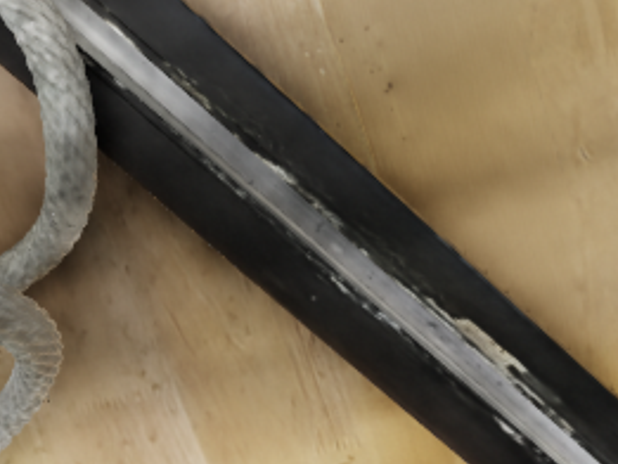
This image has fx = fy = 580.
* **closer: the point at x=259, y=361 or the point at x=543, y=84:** the point at x=543, y=84
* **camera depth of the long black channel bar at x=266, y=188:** 248 mm
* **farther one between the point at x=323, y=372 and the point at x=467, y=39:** the point at x=323, y=372
